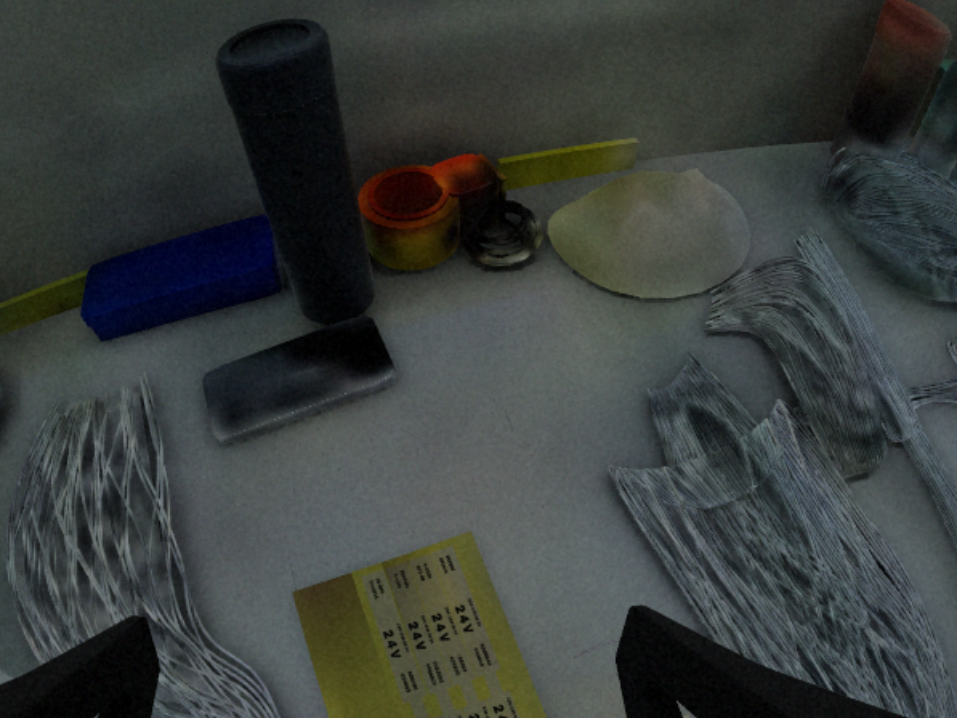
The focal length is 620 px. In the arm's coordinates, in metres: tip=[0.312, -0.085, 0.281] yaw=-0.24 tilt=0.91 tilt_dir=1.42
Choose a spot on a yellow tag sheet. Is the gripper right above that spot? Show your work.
Yellow tag sheet: pixel (401, 681)
Going straight down, the gripper lands at: (439, 711)
Gap right in the picture ≈ -0.023 m
Gap up in the picture ≈ 0.019 m
Picture right, in the arm's axes = (cos(yaw), sin(yaw)) = (cos(-0.24), sin(-0.24)) = (0.971, -0.238)
Picture up, in the arm's axes = (-sin(yaw), cos(yaw)) = (0.238, 0.971)
Move = gap right × picture right + gap up × picture up = -0.023 × (0.971, -0.238) + 0.019 × (0.238, 0.971) = (-0.018, 0.024) m
Target = tip + move = (0.312, -0.085) + (-0.018, 0.024) = (0.294, -0.061) m
Length of the move = √((-0.018)² + 0.024²) = 0.030 m
Lined up (within 0.02 m)? 0.030 ≥ 0.02, so no
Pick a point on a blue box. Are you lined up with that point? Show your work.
Blue box: pixel (223, 282)
Going straight down, the gripper lands at: (439, 711)
Gap right in the picture ≈ -0.165 m
Gap up in the picture ≈ 0.319 m
Picture right, in the arm's axes = (cos(yaw), sin(yaw)) = (cos(-0.24), sin(-0.24)) = (0.971, -0.238)
Picture up, in the arm's axes = (-sin(yaw), cos(yaw)) = (0.238, 0.971)
Move = gap right × picture right + gap up × picture up = -0.165 × (0.971, -0.238) + 0.319 × (0.238, 0.971) = (-0.084, 0.349) m
Target = tip + move = (0.312, -0.085) + (-0.084, 0.349) = (0.228, 0.264) m
Length of the move = √((-0.084)² + 0.349²) = 0.359 m
Lined up (within 0.02 m)? 0.359 ≥ 0.02, so no
